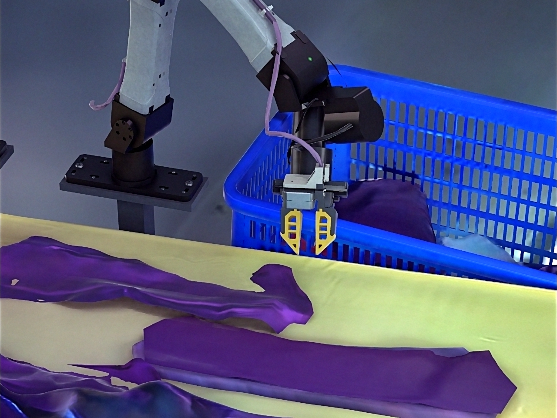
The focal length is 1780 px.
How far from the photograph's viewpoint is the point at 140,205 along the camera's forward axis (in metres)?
2.68

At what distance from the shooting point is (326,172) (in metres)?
2.31

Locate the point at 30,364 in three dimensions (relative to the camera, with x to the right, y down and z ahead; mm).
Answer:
(-326, 204, 2338)

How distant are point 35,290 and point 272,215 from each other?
1.241 ft

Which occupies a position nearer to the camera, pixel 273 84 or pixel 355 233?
pixel 273 84

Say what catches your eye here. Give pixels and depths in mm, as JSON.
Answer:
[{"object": "light purple cloth strip", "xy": [359, 406], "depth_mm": 2255}, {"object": "blue plastic crate", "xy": [381, 82], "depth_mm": 2927}]

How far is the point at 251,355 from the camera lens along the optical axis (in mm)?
2332

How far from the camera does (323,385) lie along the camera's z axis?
2279mm

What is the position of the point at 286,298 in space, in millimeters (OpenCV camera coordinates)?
(10, 123, 2447)

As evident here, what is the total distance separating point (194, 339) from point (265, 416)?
26.0 centimetres

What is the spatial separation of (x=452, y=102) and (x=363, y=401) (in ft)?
2.57

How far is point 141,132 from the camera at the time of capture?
2573 mm

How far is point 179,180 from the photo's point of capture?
266.3 centimetres

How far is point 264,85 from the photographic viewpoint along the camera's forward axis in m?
2.39

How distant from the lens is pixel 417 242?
2561 millimetres

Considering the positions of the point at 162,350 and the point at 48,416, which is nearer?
the point at 48,416

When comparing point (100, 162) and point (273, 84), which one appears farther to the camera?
point (100, 162)

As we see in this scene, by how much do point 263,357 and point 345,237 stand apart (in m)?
0.33
